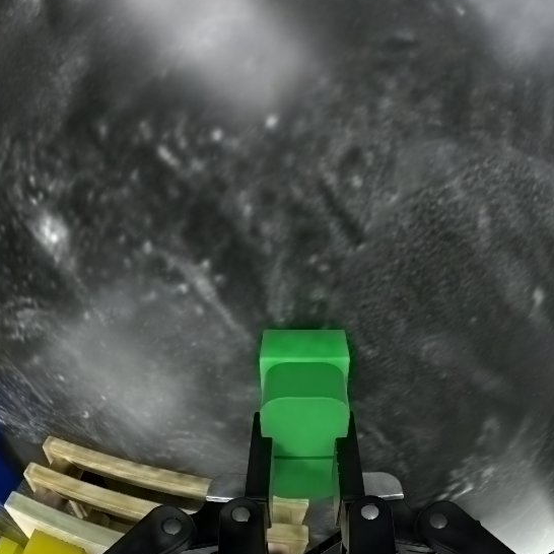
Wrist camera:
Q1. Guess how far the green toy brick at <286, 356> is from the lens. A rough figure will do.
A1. About 13 centimetres.

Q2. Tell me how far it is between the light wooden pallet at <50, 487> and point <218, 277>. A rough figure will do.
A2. About 16 centimetres.

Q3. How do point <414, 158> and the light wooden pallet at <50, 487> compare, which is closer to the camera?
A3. Point <414, 158>.

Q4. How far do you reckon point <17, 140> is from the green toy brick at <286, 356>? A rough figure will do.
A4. About 13 centimetres.

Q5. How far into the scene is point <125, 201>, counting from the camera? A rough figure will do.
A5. About 12 centimetres.

